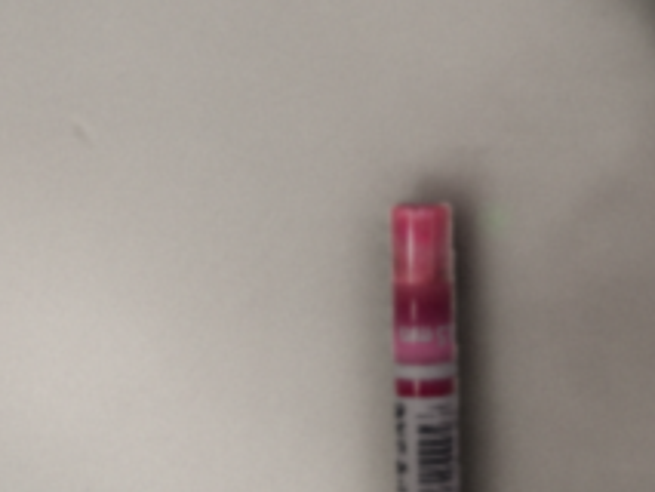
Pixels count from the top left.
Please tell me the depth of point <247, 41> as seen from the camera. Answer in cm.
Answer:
17.3 cm
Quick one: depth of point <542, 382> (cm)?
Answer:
16.7 cm
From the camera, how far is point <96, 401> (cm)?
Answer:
18.2 cm
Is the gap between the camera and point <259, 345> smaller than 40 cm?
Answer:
Yes
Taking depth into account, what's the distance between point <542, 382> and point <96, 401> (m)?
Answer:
0.073 m
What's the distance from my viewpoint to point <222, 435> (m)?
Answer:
0.178 m
